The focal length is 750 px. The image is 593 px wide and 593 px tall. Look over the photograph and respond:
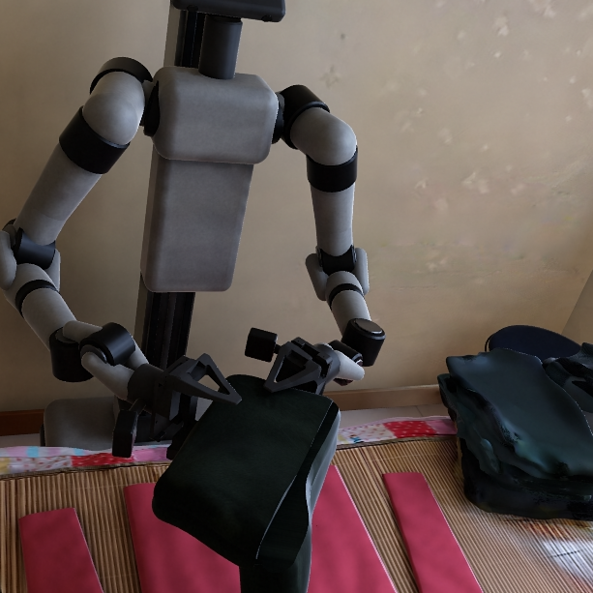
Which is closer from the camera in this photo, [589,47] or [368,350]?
[368,350]

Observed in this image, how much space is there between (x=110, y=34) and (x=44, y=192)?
0.502 m

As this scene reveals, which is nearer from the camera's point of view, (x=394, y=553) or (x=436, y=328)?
(x=394, y=553)

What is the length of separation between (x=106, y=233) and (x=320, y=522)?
0.871 metres

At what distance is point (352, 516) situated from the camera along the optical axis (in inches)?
49.23

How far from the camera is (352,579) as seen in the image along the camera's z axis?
1147mm

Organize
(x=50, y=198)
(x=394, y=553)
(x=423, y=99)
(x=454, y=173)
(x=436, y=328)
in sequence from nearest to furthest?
(x=50, y=198) → (x=394, y=553) → (x=423, y=99) → (x=454, y=173) → (x=436, y=328)

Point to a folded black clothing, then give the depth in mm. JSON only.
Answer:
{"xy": [492, 493], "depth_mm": 1312}

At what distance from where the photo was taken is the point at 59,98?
152.9 centimetres

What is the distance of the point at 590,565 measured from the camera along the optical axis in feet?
4.231

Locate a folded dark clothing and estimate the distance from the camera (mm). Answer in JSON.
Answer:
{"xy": [565, 489], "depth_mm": 1314}

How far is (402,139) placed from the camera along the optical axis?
6.063 ft

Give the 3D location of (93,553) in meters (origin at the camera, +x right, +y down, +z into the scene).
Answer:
(-0.301, 0.381, 1.107)

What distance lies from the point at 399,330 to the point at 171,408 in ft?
4.516

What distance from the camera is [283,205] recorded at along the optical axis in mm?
1847

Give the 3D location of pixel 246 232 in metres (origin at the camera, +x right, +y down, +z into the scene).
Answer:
(-0.125, -0.158, 1.856)

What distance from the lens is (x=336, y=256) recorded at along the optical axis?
1399 mm

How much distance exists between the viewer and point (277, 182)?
1.803 metres

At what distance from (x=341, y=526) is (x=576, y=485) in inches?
16.78

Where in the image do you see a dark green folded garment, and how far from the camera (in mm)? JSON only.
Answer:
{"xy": [254, 468], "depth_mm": 858}
